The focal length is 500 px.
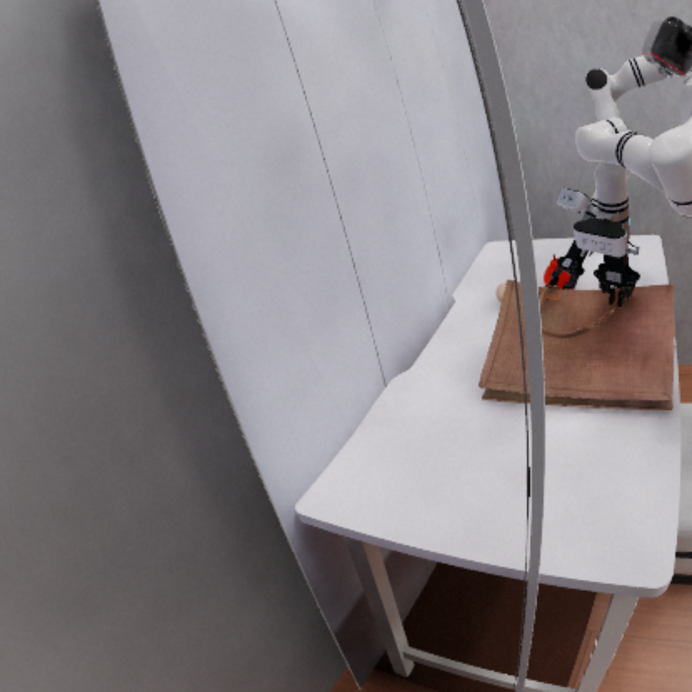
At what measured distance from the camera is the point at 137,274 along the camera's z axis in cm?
61.3

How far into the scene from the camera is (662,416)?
0.75m

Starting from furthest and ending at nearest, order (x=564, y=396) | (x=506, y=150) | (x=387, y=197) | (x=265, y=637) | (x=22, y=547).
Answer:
(x=387, y=197), (x=265, y=637), (x=564, y=396), (x=22, y=547), (x=506, y=150)

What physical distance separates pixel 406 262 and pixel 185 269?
636 mm

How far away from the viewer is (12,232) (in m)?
0.46

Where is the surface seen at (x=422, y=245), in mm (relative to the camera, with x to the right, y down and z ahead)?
(191, -242, 1200)

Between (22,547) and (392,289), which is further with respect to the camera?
(392,289)

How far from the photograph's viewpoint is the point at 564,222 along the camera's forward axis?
1837 millimetres

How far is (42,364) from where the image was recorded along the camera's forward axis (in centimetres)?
50.8

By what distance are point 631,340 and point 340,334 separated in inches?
21.67

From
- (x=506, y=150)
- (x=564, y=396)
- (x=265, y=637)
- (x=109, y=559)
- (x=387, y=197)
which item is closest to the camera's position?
(x=506, y=150)

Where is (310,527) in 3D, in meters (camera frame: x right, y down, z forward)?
(-0.057, 0.333, 0.871)

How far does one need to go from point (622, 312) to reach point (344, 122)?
663mm

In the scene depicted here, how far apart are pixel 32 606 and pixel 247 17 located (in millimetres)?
912

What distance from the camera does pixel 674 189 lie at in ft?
1.66

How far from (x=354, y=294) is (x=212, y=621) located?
26.00 inches

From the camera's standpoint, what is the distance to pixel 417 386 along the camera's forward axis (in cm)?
104.8

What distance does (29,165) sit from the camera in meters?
0.46

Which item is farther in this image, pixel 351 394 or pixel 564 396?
pixel 351 394

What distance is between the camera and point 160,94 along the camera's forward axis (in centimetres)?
52.7

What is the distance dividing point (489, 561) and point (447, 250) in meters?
0.90

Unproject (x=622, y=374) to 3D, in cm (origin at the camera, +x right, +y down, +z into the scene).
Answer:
(49.9, 6.4, 80.9)

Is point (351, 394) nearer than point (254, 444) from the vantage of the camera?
No
